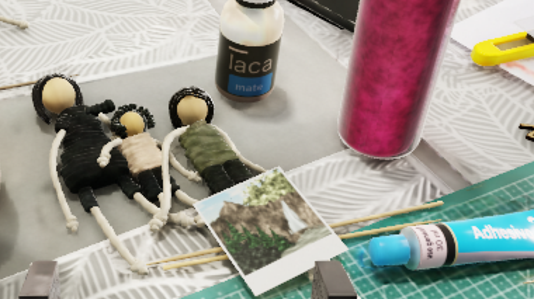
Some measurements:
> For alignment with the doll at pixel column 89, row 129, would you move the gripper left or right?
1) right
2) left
2) left
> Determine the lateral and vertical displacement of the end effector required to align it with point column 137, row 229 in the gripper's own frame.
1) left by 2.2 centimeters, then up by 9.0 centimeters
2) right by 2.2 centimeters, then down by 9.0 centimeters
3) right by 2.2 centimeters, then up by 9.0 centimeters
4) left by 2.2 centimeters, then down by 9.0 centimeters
4) left by 2.2 centimeters, then down by 9.0 centimeters
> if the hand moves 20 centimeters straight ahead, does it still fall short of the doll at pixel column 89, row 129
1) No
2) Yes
2) Yes
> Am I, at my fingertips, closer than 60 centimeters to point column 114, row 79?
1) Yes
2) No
1) Yes
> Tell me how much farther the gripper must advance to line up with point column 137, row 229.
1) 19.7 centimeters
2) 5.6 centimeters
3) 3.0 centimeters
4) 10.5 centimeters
1) 19.7 centimeters
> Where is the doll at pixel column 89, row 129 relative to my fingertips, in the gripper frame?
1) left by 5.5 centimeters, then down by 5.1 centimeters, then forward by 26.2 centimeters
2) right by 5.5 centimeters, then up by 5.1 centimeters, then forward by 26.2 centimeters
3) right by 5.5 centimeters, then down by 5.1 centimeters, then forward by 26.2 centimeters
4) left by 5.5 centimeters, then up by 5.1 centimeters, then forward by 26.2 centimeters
1) left by 5.5 centimeters, then down by 5.1 centimeters, then forward by 26.2 centimeters
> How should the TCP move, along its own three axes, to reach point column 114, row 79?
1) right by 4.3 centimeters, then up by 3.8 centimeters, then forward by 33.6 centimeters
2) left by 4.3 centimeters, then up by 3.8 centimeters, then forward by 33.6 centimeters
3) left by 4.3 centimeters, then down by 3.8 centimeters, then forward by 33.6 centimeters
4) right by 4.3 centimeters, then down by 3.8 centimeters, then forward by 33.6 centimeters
3) left by 4.3 centimeters, then down by 3.8 centimeters, then forward by 33.6 centimeters
